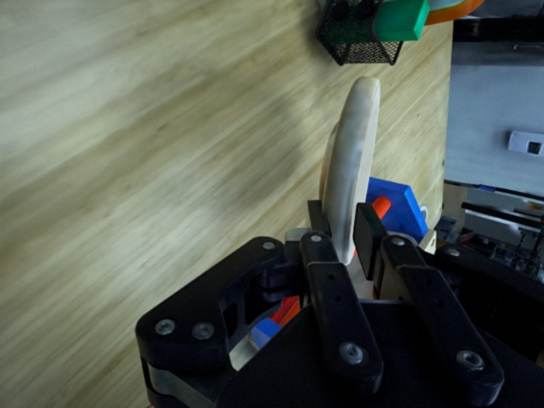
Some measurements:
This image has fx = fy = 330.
Guess how far the black mesh organizer at (364, 13) is from the lens.
a. 619 mm b. 1330 mm c. 288 mm
Answer: c
Quick one: point (150, 19) or point (494, 134), which is farther out from the camera?
a. point (150, 19) b. point (494, 134)
Answer: b
Checking: how far is point (182, 26) from my camera right now?
a. 240 mm b. 159 mm
Answer: a
Who is nearer to the camera, point (105, 320) or point (389, 375)?
a. point (105, 320) b. point (389, 375)
Answer: b
Guess how far point (136, 407) is from the lens.
a. 305 mm b. 158 mm
Answer: a
More than 98 mm between the camera and point (17, 333)?
a. No b. Yes
Answer: b
How long would a straight line from point (17, 333) to the black mesh organizer at (364, 13) be?
a. 179 mm b. 252 mm c. 500 mm d. 355 mm
Answer: d
